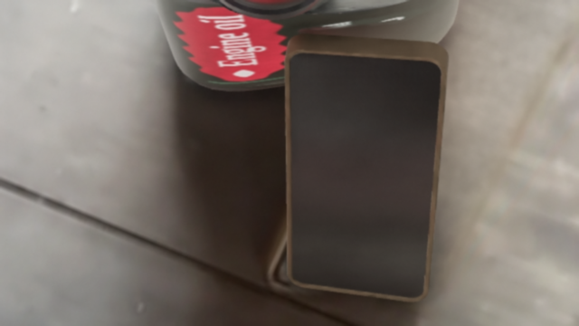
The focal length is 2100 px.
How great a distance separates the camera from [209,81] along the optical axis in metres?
0.877

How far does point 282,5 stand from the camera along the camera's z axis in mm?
699

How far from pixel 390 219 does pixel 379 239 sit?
0.046 feet

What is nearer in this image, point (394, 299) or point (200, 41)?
point (200, 41)

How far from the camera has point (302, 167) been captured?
83.2 centimetres

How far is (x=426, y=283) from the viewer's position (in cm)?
87.5

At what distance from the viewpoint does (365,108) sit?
2.630 feet

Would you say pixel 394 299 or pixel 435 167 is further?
pixel 394 299

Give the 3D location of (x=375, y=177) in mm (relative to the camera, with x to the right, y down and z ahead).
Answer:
(34, 6, 830)

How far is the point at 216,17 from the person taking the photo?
764mm

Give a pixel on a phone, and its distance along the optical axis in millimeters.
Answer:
[391,91], 793 millimeters

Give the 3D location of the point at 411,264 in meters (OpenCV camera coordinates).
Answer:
(0.050, 0.042, 0.869)

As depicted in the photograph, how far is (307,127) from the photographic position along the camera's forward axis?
814 mm

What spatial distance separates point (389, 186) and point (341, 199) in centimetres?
2.2

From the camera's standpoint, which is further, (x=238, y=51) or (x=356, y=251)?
(x=356, y=251)

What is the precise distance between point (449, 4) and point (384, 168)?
0.069 meters

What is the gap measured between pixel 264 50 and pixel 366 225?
8.8 cm

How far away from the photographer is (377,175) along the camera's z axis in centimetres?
82.9
